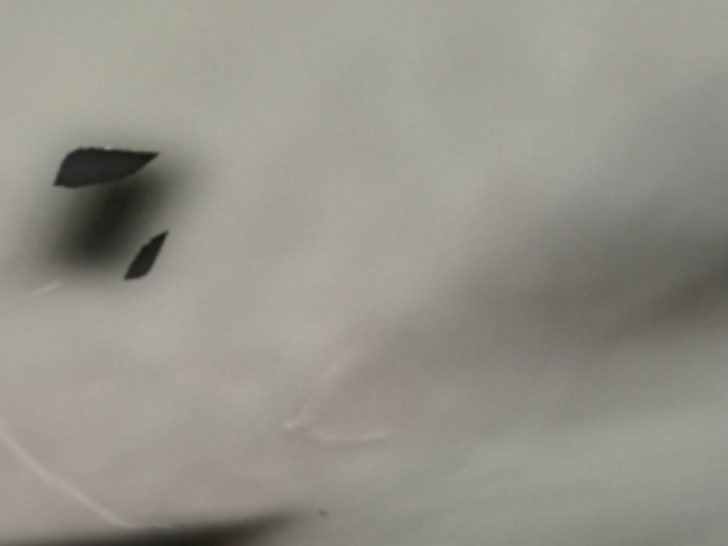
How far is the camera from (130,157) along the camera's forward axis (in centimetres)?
69.4

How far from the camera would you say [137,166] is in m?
0.702

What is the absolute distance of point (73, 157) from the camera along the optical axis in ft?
2.227

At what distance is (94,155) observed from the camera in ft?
2.239

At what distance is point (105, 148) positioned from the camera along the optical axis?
2.233ft

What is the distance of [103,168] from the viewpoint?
0.694 m

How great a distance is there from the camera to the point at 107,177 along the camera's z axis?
70.2 centimetres

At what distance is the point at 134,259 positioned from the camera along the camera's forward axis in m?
0.776
